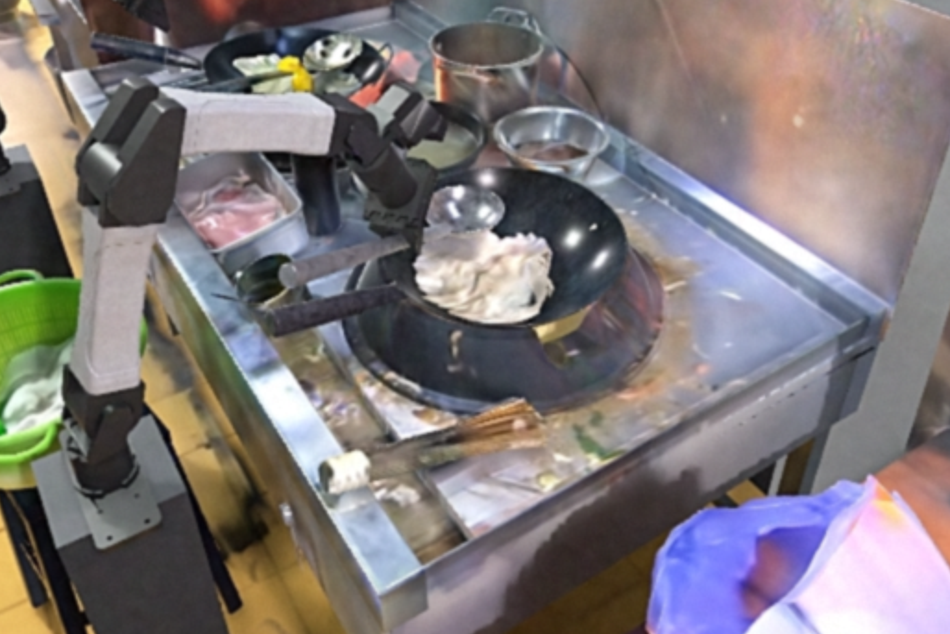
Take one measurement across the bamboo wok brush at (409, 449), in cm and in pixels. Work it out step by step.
Actual span: about 29.6 cm
Edges: (318, 471), (543, 419)
Span in pixels = sqrt((543 - 318)^2 + (471 - 419)^2) = 231 px
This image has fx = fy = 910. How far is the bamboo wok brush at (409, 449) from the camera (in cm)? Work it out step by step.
Distance from the camera = focal length * actual span / span in pixels = 910 * 29.6 / 231 = 116.6 cm
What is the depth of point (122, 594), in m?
1.052
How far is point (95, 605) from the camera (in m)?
1.036
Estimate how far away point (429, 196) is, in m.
1.191
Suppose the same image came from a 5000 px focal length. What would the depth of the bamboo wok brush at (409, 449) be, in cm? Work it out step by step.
Distance from the camera = focal length * actual span / span in pixels = 5000 * 29.6 / 231 = 640.7 cm
